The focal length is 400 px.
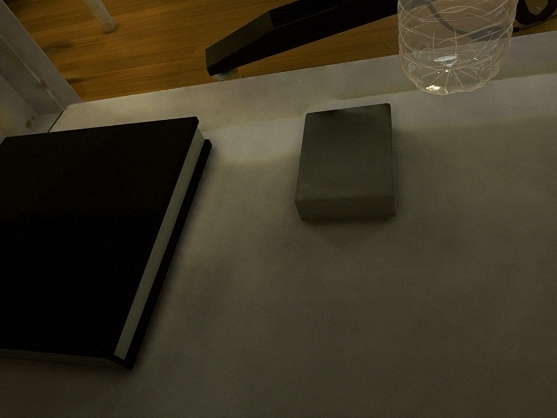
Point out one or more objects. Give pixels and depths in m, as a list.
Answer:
- small box [359,164]: 0.207 m

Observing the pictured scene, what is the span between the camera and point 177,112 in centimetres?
31.3

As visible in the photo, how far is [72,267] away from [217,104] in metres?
0.158

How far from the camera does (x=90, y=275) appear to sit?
8.00 inches

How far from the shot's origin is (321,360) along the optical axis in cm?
17.2

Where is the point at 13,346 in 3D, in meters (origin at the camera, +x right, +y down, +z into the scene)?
(-0.125, 0.065, 0.190)

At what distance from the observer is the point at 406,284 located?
0.182 metres

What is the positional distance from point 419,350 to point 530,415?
41 mm

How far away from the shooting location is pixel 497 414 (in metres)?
0.144

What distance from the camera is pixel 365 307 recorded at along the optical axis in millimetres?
180

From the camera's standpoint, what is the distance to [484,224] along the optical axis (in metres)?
0.189

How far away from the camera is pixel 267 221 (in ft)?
0.737

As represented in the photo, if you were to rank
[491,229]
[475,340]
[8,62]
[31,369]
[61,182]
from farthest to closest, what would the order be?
[8,62]
[61,182]
[31,369]
[491,229]
[475,340]

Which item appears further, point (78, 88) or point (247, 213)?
point (78, 88)

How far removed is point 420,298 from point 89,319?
0.151 m

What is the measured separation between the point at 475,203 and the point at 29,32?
1827 mm

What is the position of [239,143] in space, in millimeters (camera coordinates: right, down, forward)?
(-27, -44, 271)

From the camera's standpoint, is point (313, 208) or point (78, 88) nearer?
point (313, 208)
